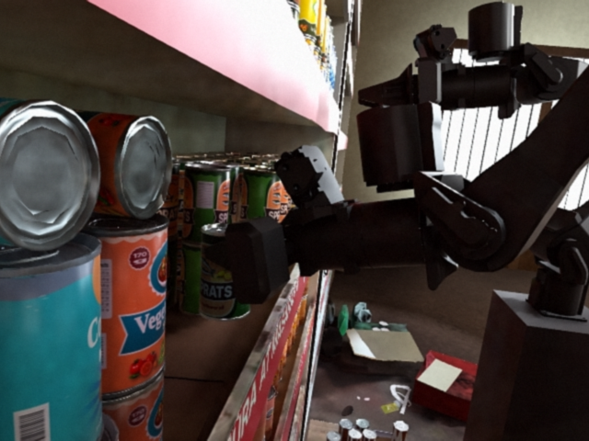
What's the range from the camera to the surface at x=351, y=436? about 144.0 centimetres
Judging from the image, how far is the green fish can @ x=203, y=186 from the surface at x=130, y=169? about 24.9 centimetres
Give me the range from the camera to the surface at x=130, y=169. about 19.6 centimetres
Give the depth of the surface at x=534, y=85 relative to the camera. about 51.0 centimetres
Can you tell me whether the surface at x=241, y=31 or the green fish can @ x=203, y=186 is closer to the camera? the surface at x=241, y=31
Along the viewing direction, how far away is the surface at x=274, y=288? about 29.1 centimetres
